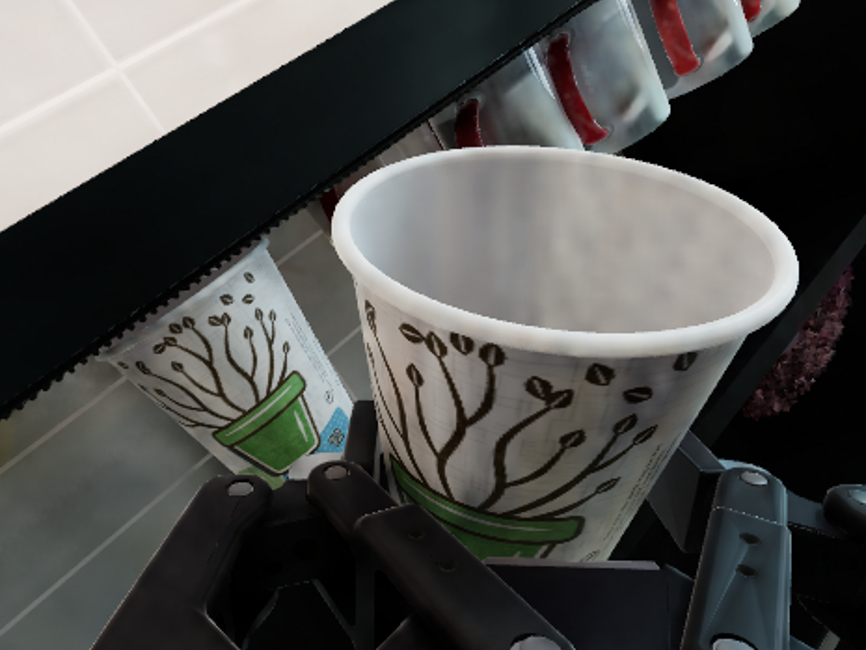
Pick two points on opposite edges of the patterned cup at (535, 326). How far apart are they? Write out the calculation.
Real size ≈ 8.3 cm
Edges: (346, 192), (685, 432)
Size in the image = √((685 - 346)² + (432 - 192)²) = 415 px
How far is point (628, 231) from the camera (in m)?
0.153
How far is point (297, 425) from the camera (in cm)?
25.7
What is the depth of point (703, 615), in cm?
7.9
